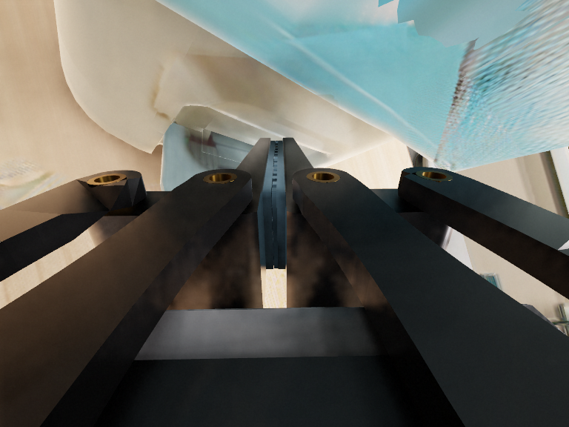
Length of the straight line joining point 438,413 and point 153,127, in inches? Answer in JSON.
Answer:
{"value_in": 4.8}
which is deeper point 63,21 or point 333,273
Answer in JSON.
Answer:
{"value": "point 63,21"}
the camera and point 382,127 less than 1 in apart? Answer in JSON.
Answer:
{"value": false}
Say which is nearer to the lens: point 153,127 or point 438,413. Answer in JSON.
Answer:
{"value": "point 438,413"}
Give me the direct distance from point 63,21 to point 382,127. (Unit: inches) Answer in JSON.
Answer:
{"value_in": 4.3}
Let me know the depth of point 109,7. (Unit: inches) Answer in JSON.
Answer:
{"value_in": 2.6}
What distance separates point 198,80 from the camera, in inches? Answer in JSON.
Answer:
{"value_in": 3.1}
